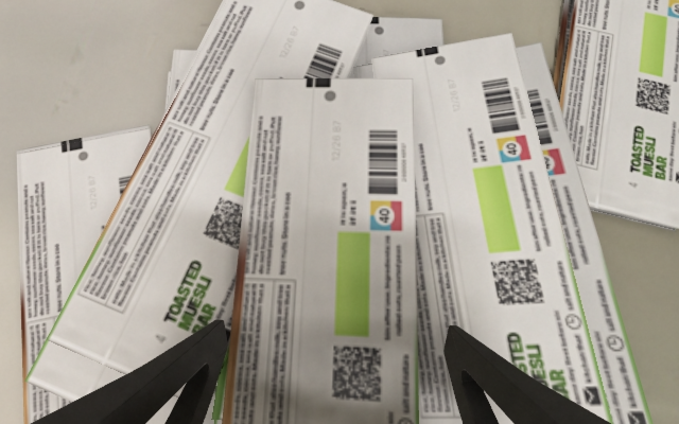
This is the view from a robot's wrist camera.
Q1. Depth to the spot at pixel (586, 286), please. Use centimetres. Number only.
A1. 12.0

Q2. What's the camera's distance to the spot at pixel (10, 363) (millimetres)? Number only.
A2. 142

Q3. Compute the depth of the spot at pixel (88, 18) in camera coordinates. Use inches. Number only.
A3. 6.9

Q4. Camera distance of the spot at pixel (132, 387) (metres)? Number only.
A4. 0.062

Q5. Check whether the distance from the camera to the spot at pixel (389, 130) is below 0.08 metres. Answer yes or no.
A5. No

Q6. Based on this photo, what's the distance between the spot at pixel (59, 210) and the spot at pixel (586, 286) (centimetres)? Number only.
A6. 27.3

